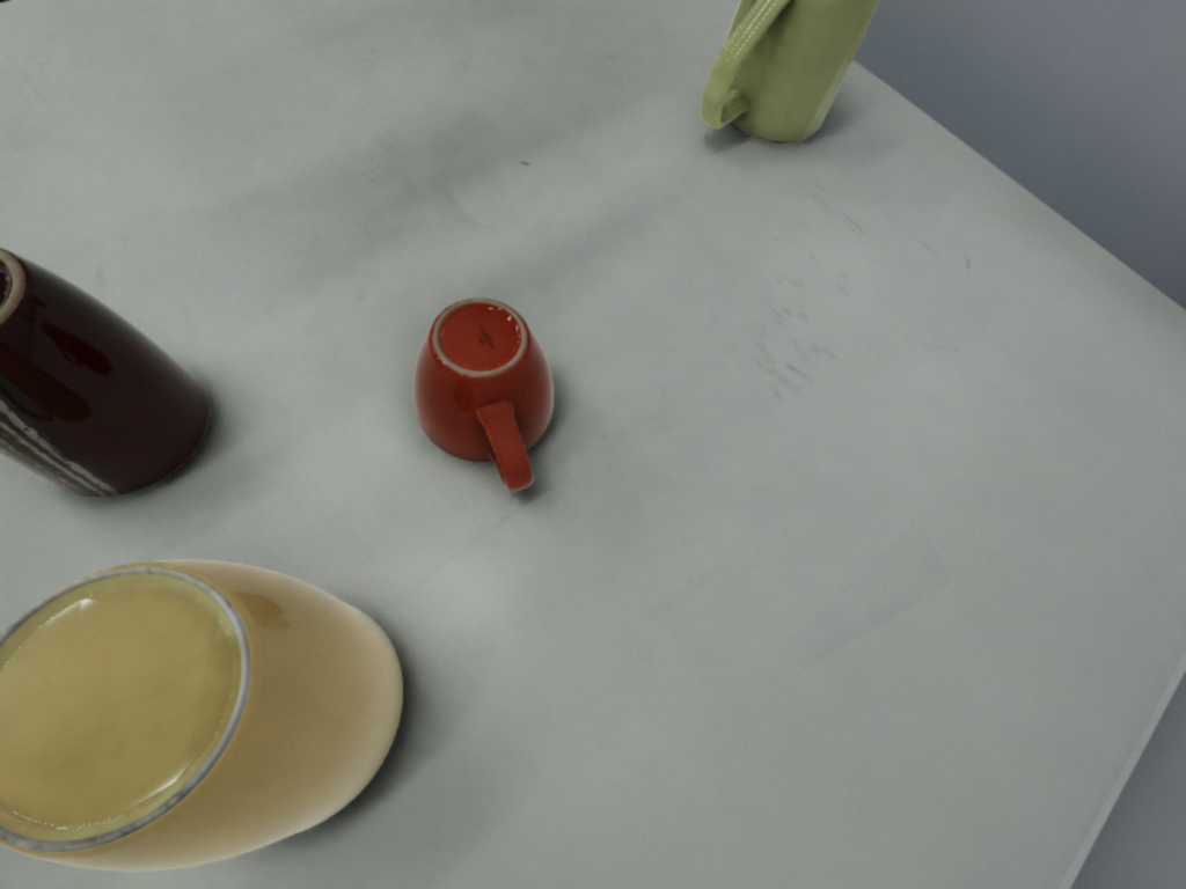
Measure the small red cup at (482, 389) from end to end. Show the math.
Real size ≈ 7.2 cm
Endpoints: (463, 459), (507, 305)
Size in the image = √((507 - 463)² + (459 - 305)²) = 160 px
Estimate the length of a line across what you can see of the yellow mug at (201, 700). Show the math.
Real size ≈ 7.2 cm
Endpoints: (201, 560), (201, 864)
Size in the image = 864 - 560 = 304 px
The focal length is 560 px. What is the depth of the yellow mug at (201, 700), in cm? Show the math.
Depth = focal length × real size / size in the image = 560 × 7.2 / 304 = 13.3 cm
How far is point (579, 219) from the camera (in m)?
0.333
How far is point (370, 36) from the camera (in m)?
0.375
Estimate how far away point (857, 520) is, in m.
0.276
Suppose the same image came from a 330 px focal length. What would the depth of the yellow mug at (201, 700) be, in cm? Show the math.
Depth = focal length × real size / size in the image = 330 × 7.2 / 304 = 7.8 cm
